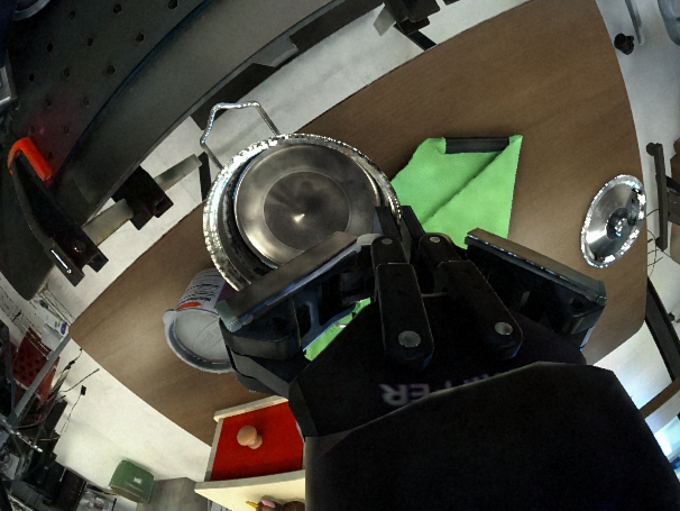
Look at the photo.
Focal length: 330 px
1. Is the target, the steel pot lid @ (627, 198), left or right of where the fingers are?
right
2. What forward distance along the tool axis separates the fingertips from the steel pot lid?
about 0.064 m
